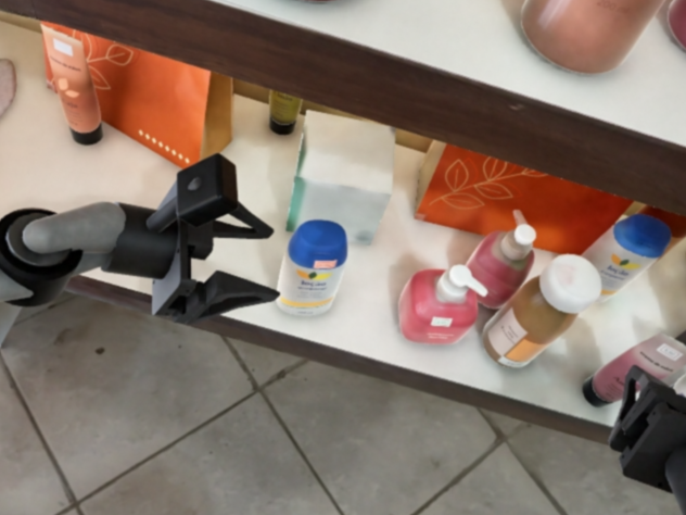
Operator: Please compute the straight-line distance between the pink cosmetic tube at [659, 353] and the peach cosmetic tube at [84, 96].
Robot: Approx. 24.1 in
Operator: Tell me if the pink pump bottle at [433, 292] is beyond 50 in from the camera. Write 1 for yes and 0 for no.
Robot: 0
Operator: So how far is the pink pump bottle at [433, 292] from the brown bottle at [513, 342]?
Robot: Approx. 3.8 in
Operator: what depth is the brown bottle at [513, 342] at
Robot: Approx. 24.0 in
